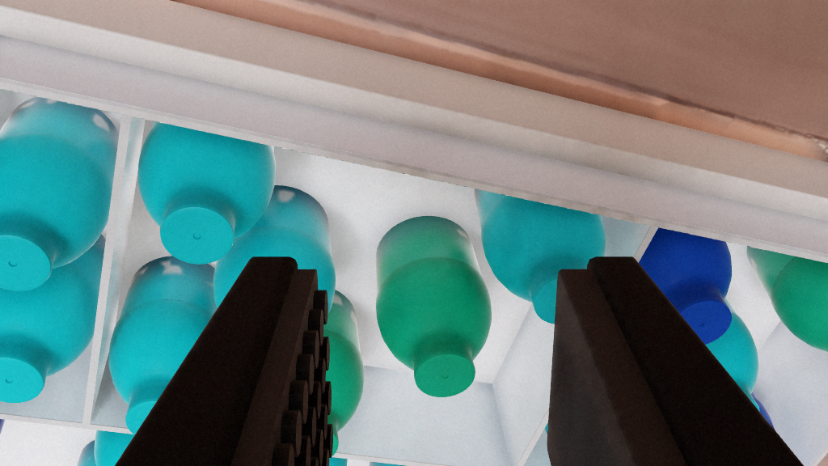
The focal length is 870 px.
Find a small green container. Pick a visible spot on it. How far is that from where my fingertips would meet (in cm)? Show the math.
Where the fingertips would meet: at (442, 370), depth ~ 8.3 cm
Small green container: at (432, 305), depth ~ 18.0 cm
Ahead = object depth - fingertip depth = 18.0 - 8.3 = 9.7 cm
Right of the fingertips ~ 0.1 cm
Down from the fingertips ~ 0.2 cm
Straight-line distance = sqrt(ahead**2 + right**2 + down**2) = sqrt(9.7**2 + 0.1**2 + 0.2**2) = 9.7 cm
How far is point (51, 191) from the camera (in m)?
0.154
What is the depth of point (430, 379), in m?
0.177
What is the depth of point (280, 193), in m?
0.190
